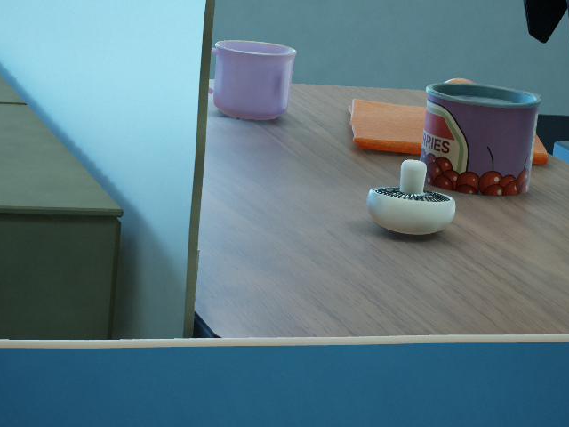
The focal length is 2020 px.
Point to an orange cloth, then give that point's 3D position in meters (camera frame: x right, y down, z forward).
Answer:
(393, 130), at (0.069, -0.052, 1.275)

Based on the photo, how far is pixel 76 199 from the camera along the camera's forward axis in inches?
36.35

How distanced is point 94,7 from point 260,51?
0.327m

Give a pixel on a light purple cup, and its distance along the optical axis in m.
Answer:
(247,95), 1.293 m

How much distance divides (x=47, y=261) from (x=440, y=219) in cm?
21.4

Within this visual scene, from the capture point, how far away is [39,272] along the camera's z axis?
90.9 cm

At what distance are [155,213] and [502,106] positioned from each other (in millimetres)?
305

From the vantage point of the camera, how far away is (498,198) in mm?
1138

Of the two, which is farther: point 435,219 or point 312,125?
point 312,125

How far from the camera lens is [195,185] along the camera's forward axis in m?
0.830

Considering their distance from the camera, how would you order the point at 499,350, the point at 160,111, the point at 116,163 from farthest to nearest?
the point at 116,163 > the point at 160,111 > the point at 499,350

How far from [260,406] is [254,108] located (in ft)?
1.675

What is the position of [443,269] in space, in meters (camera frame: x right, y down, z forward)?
(0.076, 0.027, 0.966)

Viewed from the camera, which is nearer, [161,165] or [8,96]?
[161,165]

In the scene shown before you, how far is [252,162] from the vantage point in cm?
117.0

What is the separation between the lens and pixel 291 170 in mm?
1158

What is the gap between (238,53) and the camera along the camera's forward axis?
1.288 meters

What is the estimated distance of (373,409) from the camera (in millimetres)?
821

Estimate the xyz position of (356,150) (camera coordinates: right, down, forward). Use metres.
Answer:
(0.044, -0.038, 1.235)
